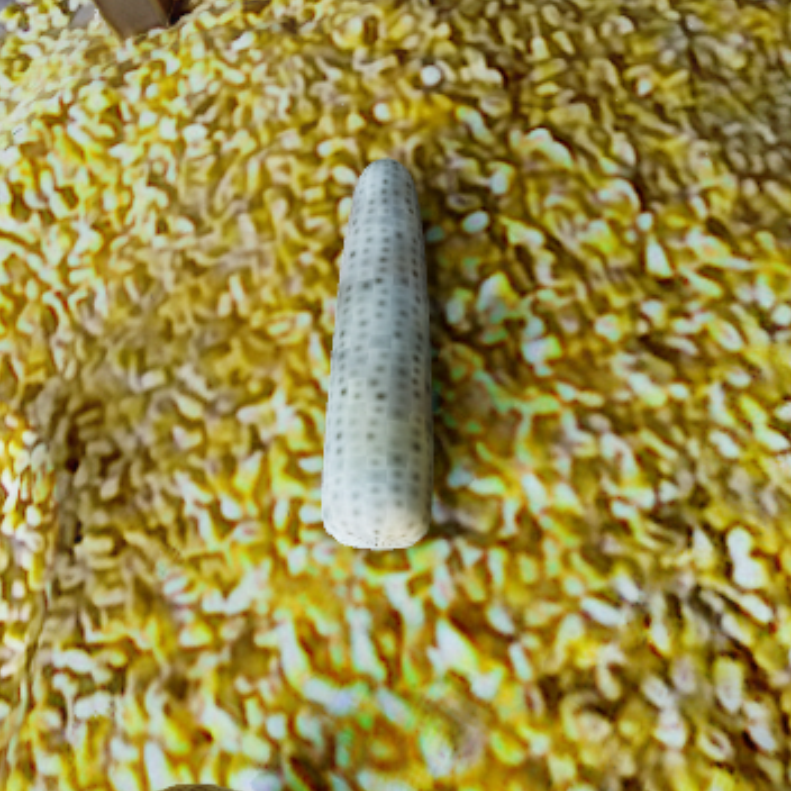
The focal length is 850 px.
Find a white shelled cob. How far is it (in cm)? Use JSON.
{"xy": [376, 394], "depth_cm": 25.4}
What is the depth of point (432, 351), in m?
0.285
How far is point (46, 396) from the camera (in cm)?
35.6
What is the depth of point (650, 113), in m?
0.337
